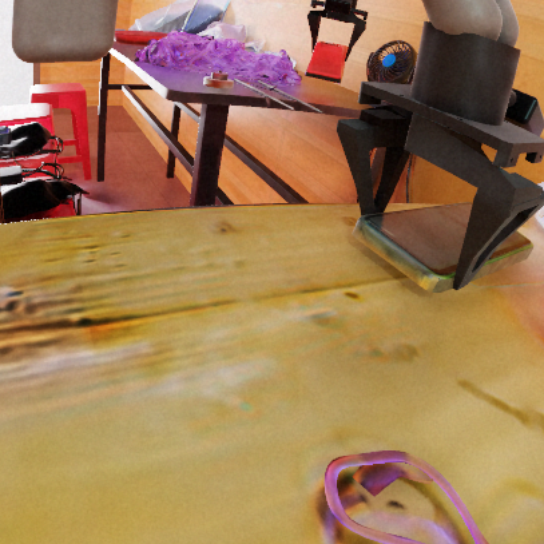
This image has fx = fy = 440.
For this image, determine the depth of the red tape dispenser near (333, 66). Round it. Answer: 68 cm.
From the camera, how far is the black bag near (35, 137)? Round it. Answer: 104 cm.
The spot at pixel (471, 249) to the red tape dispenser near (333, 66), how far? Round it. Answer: 57 cm.
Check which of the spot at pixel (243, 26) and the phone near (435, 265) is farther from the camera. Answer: The spot at pixel (243, 26).
